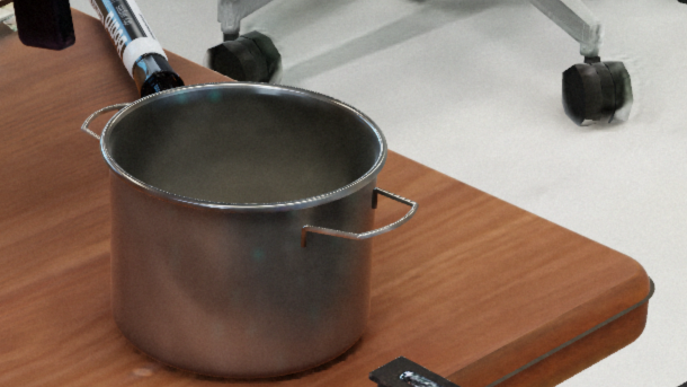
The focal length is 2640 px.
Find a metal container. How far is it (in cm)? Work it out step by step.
Position in the image: (266, 290)
Edge pixels: (110, 251), (413, 200)
Size in the image = √((413 - 110)² + (251 - 200)²) = 307 px
Actual size ≈ 10.4 cm
Depth = focal length · actual size / size in the image = 2640 · 10.4 / 307 = 89.4 cm
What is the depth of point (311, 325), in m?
0.88
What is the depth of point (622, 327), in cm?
96.1
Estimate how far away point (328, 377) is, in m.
0.89
